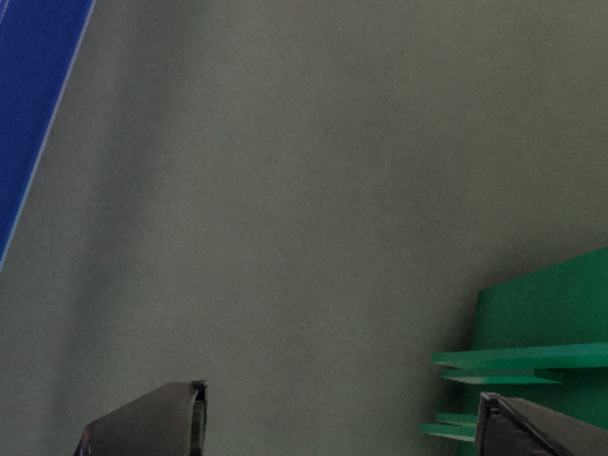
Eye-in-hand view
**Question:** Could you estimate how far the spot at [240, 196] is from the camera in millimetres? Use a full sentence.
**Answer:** The depth of the spot at [240, 196] is 209 mm.

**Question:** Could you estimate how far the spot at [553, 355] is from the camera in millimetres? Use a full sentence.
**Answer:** The depth of the spot at [553, 355] is 172 mm.

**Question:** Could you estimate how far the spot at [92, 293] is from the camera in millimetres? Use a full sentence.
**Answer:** The depth of the spot at [92, 293] is 199 mm.

